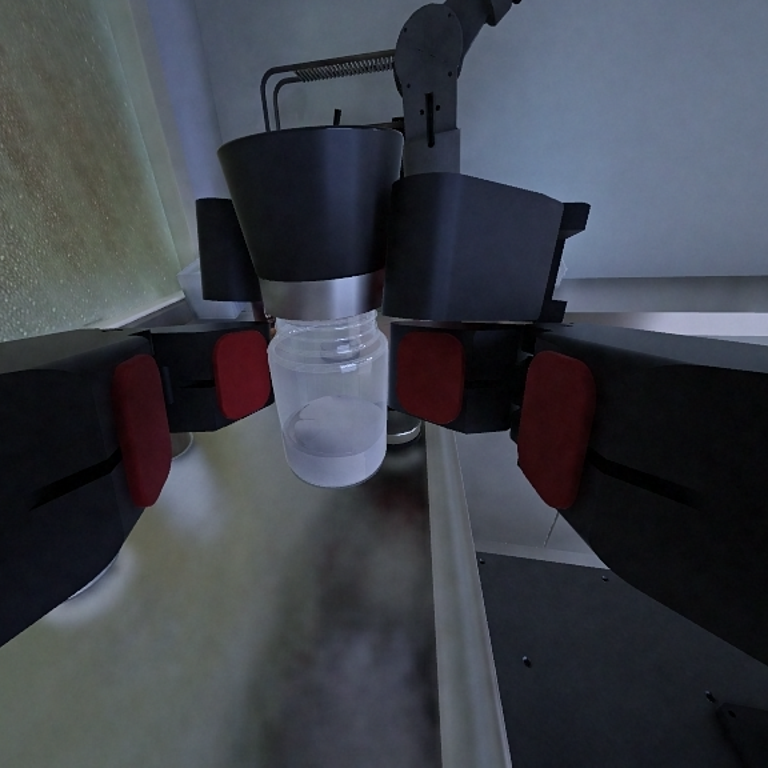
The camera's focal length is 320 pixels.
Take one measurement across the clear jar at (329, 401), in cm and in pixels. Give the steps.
Actual size ≈ 4.9 cm
Edge pixels: (276, 406), (387, 396)
Size in the image = √((387 − 276)² + (406 − 396)²) = 111 px
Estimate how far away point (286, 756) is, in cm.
13.4
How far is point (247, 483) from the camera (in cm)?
26.8
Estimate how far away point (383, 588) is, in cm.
19.0
